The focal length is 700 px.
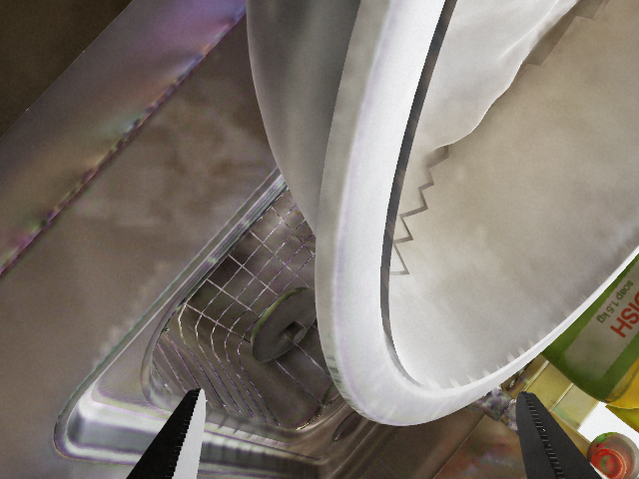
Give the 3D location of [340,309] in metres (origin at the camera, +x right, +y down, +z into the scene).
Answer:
(0.005, 0.015, 0.152)

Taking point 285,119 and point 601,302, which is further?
point 601,302

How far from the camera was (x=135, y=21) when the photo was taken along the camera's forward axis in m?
0.251

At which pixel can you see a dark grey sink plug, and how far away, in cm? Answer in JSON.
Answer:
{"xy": [273, 330], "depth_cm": 56.3}

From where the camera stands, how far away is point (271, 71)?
18.4cm

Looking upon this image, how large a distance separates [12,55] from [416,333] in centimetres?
96.6

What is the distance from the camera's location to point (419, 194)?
1.140 feet

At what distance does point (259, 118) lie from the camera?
0.900 ft

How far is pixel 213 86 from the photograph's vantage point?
0.808 ft

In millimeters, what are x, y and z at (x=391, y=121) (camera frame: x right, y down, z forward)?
(13, -21, 121)

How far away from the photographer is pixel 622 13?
37.9 centimetres

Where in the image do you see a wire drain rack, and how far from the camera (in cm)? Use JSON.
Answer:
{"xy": [276, 200], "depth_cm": 34.0}

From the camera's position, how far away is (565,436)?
11.2cm

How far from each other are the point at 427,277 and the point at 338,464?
15.35 inches

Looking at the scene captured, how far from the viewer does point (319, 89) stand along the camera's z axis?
15.8 centimetres

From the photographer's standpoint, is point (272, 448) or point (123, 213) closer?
point (123, 213)

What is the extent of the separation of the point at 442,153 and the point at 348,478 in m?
0.453

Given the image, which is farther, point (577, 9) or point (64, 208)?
point (577, 9)

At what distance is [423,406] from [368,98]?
0.155m
